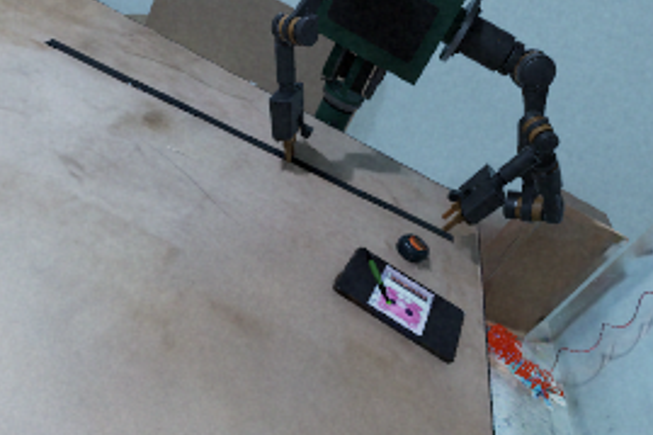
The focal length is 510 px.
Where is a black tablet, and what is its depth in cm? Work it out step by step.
Location: (430, 321)
Edges: (345, 266), (458, 339)
Span in pixels = √((458 − 345)² + (339 − 266)²) = 135 px
Physical span ≈ 25.8 cm
Distance from the camera = focal length × physical span / span in pixels = 510 × 25.8 / 135 = 97.5 cm
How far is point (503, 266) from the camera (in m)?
2.32
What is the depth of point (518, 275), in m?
2.32
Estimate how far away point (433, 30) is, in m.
1.22
